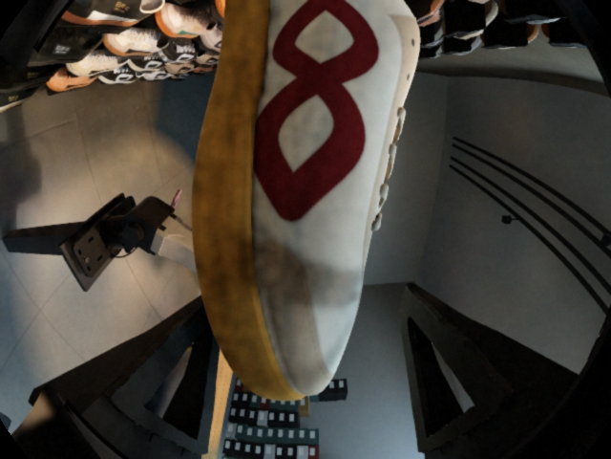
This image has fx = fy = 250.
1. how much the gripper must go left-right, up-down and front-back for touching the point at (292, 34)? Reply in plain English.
In the end effector's own frame, reaching the point at (292, 34) takes a move of 6 millimeters to the left, 99 millimeters up and 28 millimeters forward.
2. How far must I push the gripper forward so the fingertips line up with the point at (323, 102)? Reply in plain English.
The forward distance from the fingertips along the tool axis to the point at (323, 102) is 7 millimeters.
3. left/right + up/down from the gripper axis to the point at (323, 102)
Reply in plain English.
The alignment correction needed for the point at (323, 102) in the end effector's frame is 4 millimeters to the right and 73 millimeters up.
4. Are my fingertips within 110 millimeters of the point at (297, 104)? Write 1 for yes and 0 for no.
1
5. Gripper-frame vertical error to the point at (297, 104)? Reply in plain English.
In the gripper's own frame, the vertical correction needed to align with the point at (297, 104) is 72 millimeters up.
